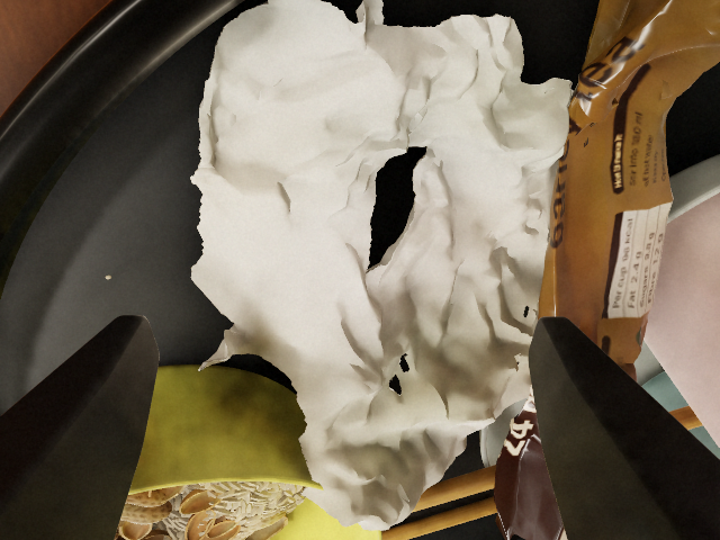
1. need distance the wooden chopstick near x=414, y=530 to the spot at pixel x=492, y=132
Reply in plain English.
The estimated distance from the spot at pixel x=492, y=132 to the wooden chopstick near x=414, y=530 is 8.7 inches.
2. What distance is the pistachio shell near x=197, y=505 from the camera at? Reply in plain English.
The depth of the pistachio shell near x=197, y=505 is 7.1 inches.
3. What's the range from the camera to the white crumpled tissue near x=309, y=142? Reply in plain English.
The camera is separated from the white crumpled tissue near x=309, y=142 by 4.2 inches.
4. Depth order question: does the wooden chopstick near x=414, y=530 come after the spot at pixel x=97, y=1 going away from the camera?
yep
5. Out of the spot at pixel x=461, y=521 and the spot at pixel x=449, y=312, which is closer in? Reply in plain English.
In this photo, of the spot at pixel x=461, y=521 and the spot at pixel x=449, y=312, the one closer to the camera is the spot at pixel x=449, y=312.
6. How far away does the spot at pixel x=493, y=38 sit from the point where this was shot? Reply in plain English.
Looking through the camera, the spot at pixel x=493, y=38 is about 4.2 inches away.
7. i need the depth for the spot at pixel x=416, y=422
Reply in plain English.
Seen from the camera, the spot at pixel x=416, y=422 lies at a depth of 5.4 inches.
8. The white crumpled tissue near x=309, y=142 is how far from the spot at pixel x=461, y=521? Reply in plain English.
Straight-line distance, the spot at pixel x=461, y=521 to the white crumpled tissue near x=309, y=142: 9.1 inches.
